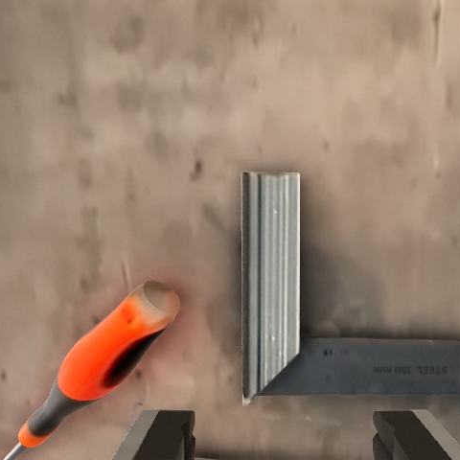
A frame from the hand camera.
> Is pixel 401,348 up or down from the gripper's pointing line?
down
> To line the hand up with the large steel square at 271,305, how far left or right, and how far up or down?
left: 0.000 m, up: 0.015 m
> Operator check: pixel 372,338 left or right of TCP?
right
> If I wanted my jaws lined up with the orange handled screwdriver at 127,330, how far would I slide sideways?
left: 0.070 m
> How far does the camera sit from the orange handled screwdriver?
0.118 m
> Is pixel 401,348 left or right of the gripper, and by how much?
right: 0.077 m
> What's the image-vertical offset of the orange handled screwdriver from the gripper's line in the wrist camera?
up: 0.010 m
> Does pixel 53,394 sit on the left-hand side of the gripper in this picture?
yep
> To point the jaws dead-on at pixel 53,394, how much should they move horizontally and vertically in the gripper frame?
left: 0.114 m, down: 0.027 m
